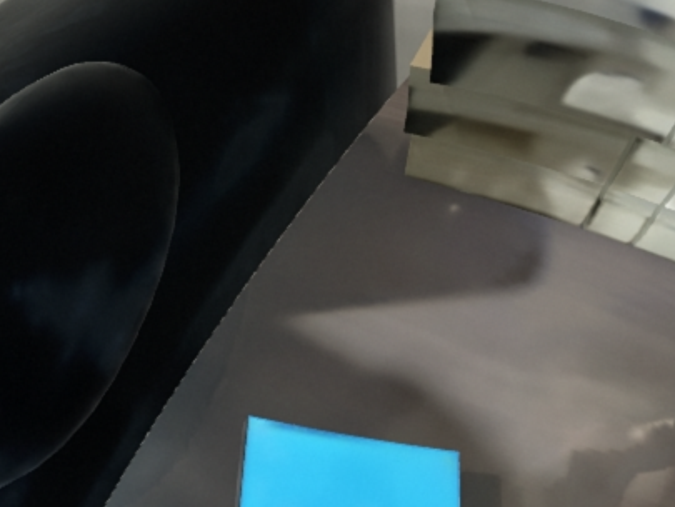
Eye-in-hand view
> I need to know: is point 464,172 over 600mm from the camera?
no
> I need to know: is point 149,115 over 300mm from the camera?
no
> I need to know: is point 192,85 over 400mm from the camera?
no
